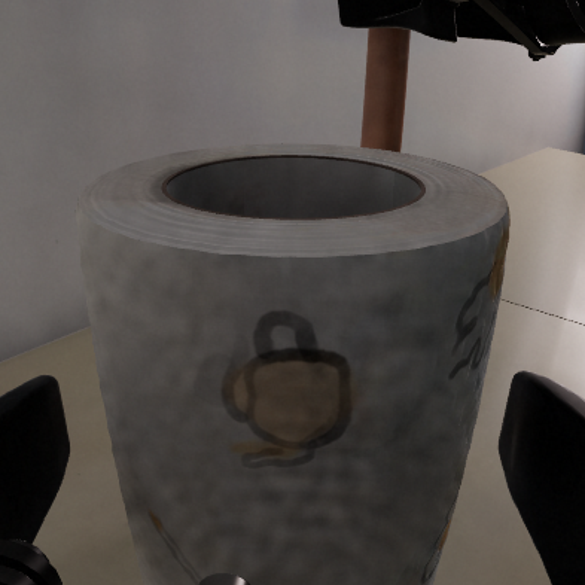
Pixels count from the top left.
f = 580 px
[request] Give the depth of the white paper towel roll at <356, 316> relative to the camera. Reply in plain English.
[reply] It's roughly 0.075 metres from the lens.
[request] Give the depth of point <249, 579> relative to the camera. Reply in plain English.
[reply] It's roughly 0.098 metres from the lens.
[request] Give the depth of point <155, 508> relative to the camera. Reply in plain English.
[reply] It's roughly 0.101 metres from the lens.
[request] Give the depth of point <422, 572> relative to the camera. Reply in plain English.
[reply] It's roughly 0.114 metres from the lens.
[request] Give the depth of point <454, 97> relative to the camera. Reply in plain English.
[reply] It's roughly 1.063 metres from the lens.
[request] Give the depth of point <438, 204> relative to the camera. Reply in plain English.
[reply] It's roughly 0.093 metres from the lens.
